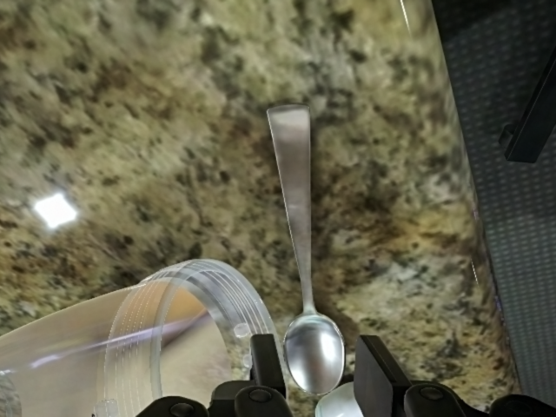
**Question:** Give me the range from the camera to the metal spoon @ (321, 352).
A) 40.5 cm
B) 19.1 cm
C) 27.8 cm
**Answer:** C

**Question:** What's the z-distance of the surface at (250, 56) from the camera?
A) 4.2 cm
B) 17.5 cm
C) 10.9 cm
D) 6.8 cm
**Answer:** B

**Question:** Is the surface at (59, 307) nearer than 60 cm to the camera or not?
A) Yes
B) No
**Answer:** A

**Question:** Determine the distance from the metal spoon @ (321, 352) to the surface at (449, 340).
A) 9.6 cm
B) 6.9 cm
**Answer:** B

